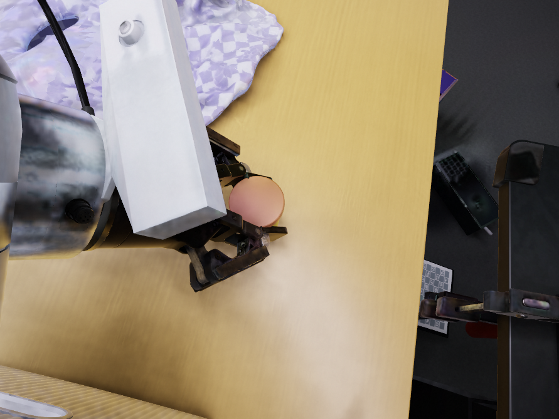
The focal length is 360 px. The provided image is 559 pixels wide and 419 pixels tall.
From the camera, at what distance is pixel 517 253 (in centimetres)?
29.2

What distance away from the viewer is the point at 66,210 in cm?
18.0

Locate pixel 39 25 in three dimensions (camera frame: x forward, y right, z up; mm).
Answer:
(415, -263, 202)

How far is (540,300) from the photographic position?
235 millimetres

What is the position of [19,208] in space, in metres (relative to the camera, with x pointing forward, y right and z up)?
(0.167, -0.116, 0.000)

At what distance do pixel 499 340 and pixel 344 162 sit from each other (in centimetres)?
23.0

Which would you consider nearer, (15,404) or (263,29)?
(15,404)

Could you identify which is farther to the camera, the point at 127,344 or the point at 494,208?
the point at 494,208

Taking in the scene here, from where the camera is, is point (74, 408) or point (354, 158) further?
point (354, 158)

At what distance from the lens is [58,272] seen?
367 millimetres

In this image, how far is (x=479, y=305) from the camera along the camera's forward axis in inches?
11.12

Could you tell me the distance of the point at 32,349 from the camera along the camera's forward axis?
1.127ft

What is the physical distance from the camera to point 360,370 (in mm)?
336

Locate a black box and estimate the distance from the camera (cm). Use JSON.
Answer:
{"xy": [458, 181], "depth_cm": 112.4}

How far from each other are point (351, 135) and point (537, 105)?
51.27 inches

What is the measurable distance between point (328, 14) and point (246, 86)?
17.1cm

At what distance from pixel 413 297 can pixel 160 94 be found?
11.97 inches

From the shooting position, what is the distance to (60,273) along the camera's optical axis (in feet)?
1.20
